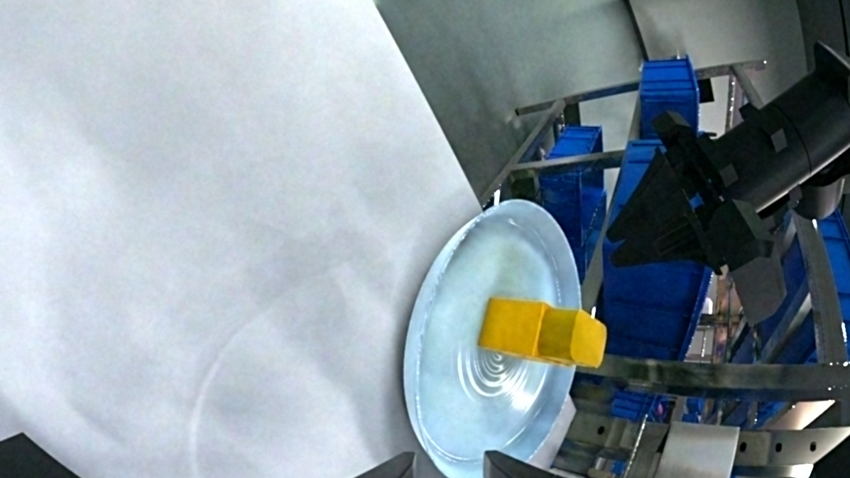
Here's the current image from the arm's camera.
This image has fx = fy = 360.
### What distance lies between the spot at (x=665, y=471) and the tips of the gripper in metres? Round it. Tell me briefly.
approx 0.28 meters

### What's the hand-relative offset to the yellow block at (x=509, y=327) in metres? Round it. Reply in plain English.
To get to the yellow block at (x=509, y=327): 0.04 meters to the right, 0.02 meters up and 0.10 meters forward.

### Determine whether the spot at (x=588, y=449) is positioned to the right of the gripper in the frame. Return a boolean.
True

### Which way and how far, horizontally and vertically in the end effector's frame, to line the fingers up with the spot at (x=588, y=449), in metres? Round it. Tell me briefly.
You'd move 0.20 meters to the right and 0.23 meters down.

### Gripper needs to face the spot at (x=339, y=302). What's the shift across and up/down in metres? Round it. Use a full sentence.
0.05 meters to the left and 0.05 meters up should do it.

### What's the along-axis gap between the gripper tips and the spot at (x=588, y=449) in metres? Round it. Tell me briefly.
About 0.32 meters along the axis.

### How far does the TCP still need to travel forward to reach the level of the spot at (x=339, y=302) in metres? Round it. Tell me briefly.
0.05 meters in the pointing direction.

